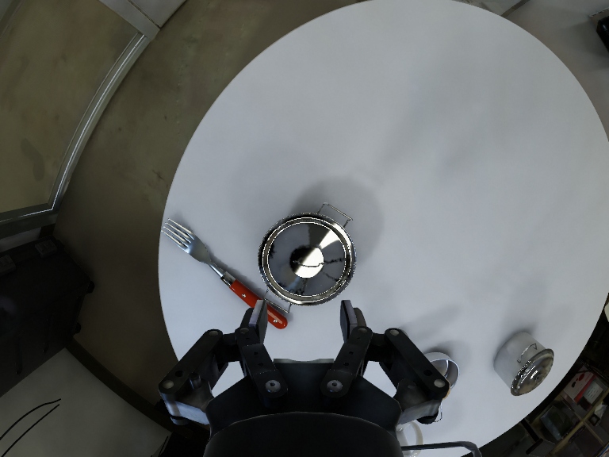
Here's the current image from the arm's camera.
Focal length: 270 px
Test: the metal cookware at (293, 247) width greater than 5 centimetres?
Answer: yep
please estimate depth for the fork at (235, 286)
Answer: 31.3 centimetres
